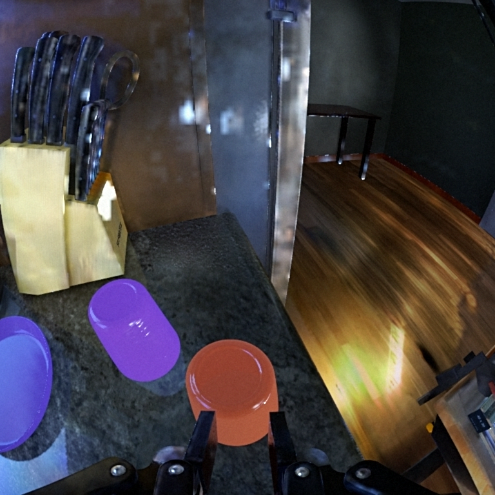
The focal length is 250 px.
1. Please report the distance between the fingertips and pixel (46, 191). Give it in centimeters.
~28.2 centimeters
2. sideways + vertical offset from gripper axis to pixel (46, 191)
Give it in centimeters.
left by 21.5 centimeters, up by 14.9 centimeters
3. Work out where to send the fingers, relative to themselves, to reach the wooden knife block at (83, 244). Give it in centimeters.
left by 20.1 centimeters, up by 9.5 centimeters, forward by 16.7 centimeters
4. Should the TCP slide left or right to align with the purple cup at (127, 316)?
left
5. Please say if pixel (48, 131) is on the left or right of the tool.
left
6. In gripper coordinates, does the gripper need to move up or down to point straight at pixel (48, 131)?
up
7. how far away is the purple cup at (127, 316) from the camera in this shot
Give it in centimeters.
~17.6 centimeters
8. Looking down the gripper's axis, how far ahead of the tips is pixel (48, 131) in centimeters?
~7.8 centimeters
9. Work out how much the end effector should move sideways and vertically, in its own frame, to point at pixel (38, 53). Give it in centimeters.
left by 19.8 centimeters, up by 27.1 centimeters
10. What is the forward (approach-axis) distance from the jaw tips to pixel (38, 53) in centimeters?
~2.2 centimeters
